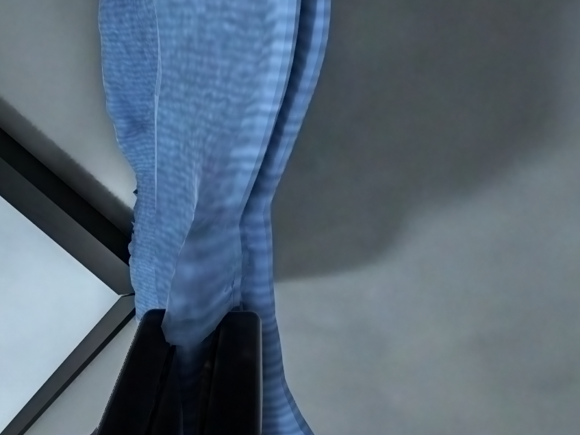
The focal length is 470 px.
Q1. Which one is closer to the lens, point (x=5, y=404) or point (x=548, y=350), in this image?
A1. Point (x=548, y=350).

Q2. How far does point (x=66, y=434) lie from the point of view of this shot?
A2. Approximately 0.299 m.

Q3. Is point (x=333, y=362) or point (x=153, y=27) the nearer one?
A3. Point (x=153, y=27).

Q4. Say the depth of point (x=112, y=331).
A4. Approximately 0.234 m.

